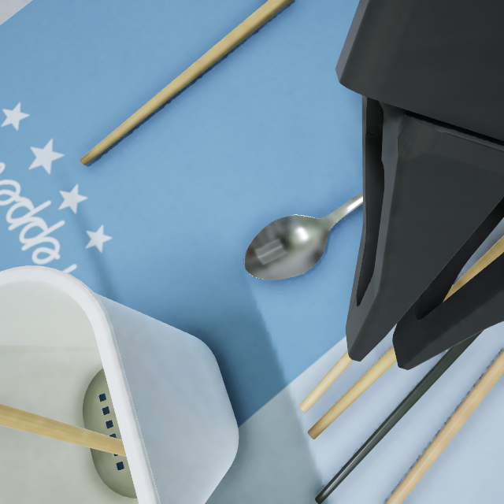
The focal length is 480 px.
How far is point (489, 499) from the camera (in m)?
0.19
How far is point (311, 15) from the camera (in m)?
0.25
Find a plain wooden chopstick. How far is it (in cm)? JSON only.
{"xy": [368, 383], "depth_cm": 19.9}
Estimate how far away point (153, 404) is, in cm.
11.4
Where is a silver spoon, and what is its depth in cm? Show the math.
Position in the image: (289, 252)
Opposite edges: (299, 215), (315, 264)
Size in the image = √((315 − 299)² + (264 − 215)²) = 52 px
True size ≈ 2.4 cm
Distance from the camera = focal length × true size / size in the image = 480 × 2.4 / 52 = 22.2 cm
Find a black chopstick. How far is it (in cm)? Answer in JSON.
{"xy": [371, 444], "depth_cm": 19.5}
